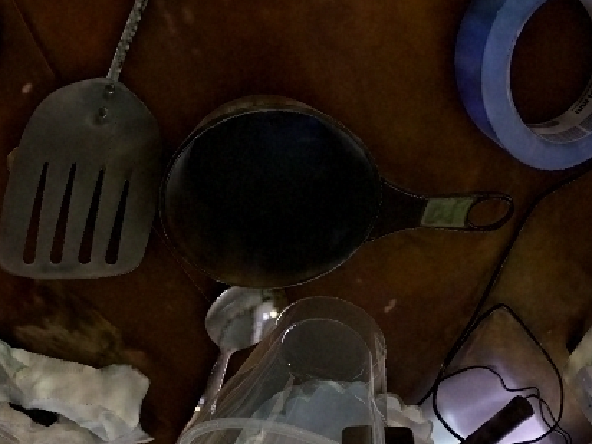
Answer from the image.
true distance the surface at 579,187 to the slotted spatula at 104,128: 0.272 m
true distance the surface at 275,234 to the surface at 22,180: 0.120 m
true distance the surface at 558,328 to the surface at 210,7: 0.337 m
